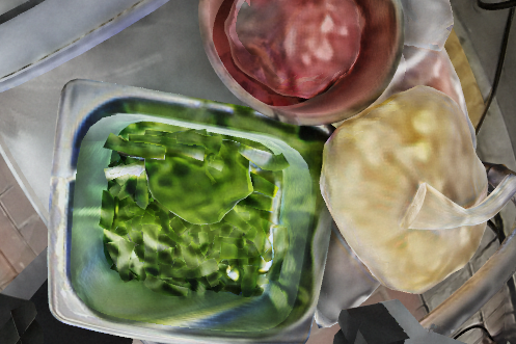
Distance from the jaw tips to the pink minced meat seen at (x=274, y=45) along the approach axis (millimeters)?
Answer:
126 millimeters
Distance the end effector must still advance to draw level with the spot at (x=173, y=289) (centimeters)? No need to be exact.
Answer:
13 centimeters
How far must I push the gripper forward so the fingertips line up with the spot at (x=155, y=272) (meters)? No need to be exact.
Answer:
0.13 meters
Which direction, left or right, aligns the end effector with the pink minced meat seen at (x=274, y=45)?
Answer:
Right
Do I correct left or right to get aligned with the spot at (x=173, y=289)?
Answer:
Left
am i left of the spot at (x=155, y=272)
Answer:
No
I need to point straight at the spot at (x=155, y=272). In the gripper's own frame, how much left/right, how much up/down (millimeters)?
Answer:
31 millimeters left, 60 millimeters down
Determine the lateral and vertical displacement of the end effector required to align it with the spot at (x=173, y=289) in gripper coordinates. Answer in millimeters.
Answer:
18 millimeters left, 71 millimeters down
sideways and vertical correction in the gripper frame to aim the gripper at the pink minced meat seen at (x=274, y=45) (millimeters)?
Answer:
43 millimeters right, 86 millimeters up
